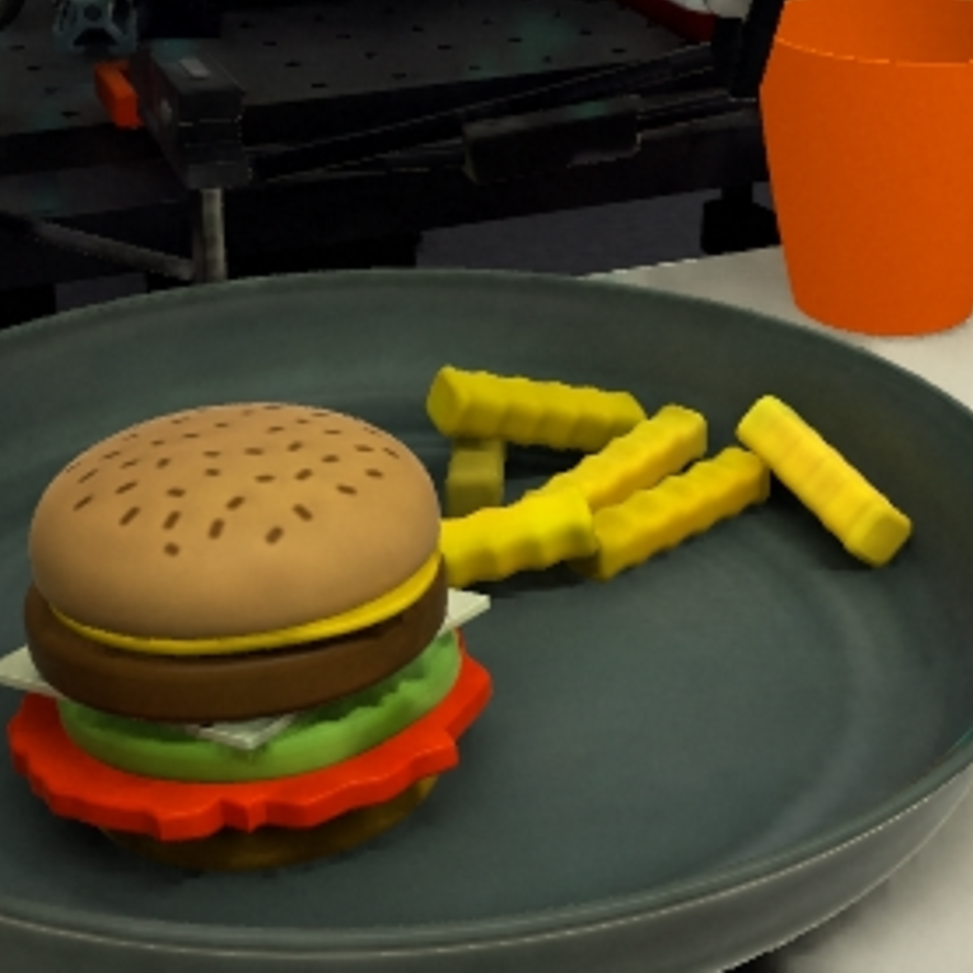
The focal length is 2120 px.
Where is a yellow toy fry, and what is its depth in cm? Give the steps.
Pixel: (603, 421)
Edges: (427, 399), (636, 424)
Size in the image = sqrt((636 - 427)^2 + (424 - 399)^2) = 210 px
Actual size: about 4.9 cm
Depth = focal length * actual size / size in the image = 2120 * 4.9 / 210 = 49.5 cm
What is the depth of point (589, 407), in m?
0.472
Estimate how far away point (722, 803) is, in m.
0.365
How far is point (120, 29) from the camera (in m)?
0.678
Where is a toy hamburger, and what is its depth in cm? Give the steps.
Pixel: (197, 544)
Edges: (238, 406), (238, 871)
Size in the image = 871 - 406 = 465 px
Actual size: about 7.6 cm
Depth = focal length * actual size / size in the image = 2120 * 7.6 / 465 = 34.6 cm
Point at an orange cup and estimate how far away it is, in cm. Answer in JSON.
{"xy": [869, 124], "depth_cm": 53.6}
